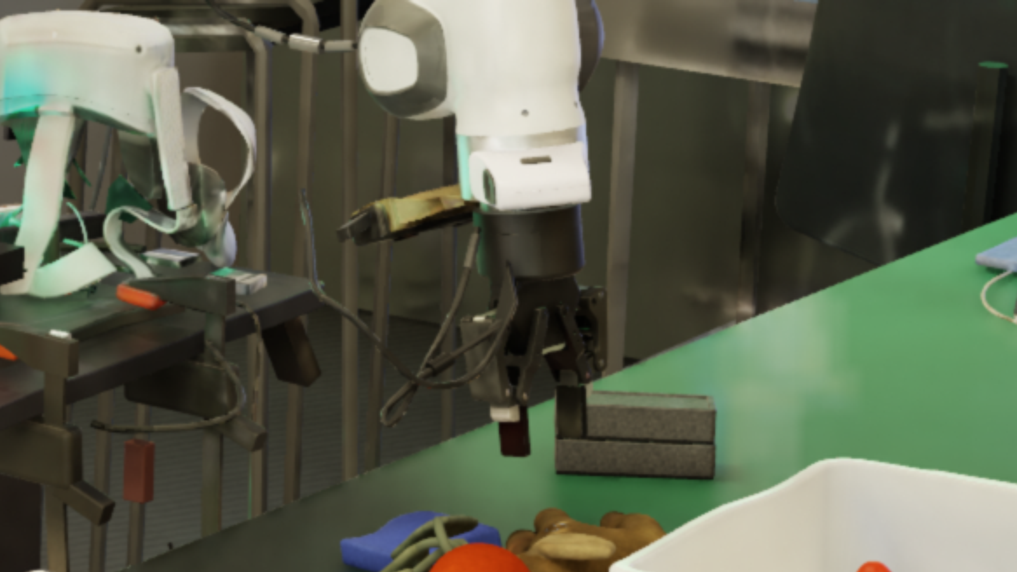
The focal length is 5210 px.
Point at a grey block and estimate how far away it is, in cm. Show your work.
Location: (576, 461)
Edge pixels: (554, 455), (714, 461)
Span in the image = √((714 − 554)² + (461 − 455)²) = 160 px
Real span ≈ 12.6 cm
Distance from the camera = focal length × real span ÷ span in the image = 5210 × 12.6 ÷ 160 = 410.3 cm
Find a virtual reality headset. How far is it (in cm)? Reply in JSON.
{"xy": [27, 49], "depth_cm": 416.0}
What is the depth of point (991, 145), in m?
5.468
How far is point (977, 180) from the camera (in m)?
5.481
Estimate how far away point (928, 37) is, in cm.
551.8
